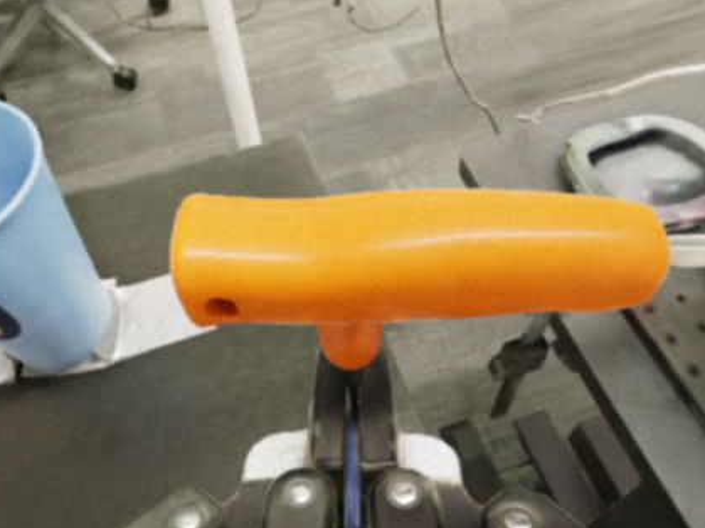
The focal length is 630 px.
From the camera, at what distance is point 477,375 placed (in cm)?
138.1

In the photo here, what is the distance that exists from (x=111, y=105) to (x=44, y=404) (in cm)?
174.1

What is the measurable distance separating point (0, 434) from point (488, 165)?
0.413 metres

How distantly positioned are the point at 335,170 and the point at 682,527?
1426mm

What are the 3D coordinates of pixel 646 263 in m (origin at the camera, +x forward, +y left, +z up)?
(0.093, -0.043, 0.000)

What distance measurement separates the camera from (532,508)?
0.340ft

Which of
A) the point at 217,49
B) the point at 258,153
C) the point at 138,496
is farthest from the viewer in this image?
the point at 217,49

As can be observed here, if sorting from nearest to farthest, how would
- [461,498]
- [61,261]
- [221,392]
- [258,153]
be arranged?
[461,498] < [61,261] < [221,392] < [258,153]

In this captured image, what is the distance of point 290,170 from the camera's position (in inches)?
17.04

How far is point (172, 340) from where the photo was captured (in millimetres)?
364

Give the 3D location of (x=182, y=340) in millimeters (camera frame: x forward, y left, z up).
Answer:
(364, 98, -44)

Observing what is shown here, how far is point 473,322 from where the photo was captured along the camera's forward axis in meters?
1.455

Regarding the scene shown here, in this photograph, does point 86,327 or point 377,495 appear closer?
point 377,495

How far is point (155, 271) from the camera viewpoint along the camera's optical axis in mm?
391

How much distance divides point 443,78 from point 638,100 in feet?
4.557

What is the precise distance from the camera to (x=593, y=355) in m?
0.445

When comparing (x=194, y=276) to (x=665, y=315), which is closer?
(x=194, y=276)

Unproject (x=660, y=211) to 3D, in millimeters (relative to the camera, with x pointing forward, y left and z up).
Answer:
(483, -235, 40)

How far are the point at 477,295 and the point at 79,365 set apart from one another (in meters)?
0.316

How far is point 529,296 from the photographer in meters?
0.095

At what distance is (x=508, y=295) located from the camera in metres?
0.095

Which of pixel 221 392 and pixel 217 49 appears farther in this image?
pixel 217 49

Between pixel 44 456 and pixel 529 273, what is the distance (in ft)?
1.043
